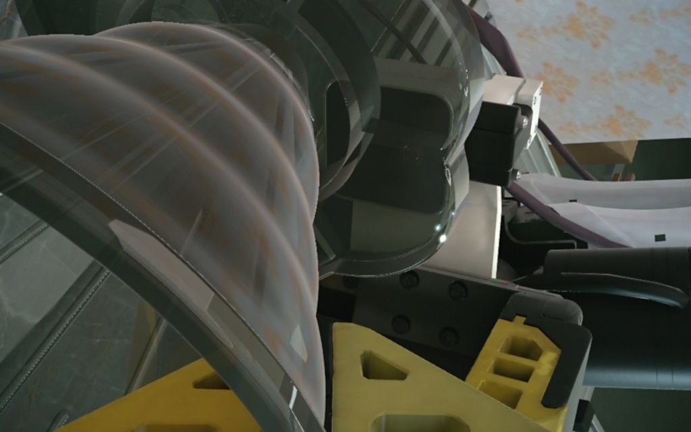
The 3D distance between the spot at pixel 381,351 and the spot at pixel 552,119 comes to 91 cm.
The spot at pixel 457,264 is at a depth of 28 cm.
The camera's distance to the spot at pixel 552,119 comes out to 97 cm.
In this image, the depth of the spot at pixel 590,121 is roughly 95 cm.
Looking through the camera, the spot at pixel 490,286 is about 25 cm away.
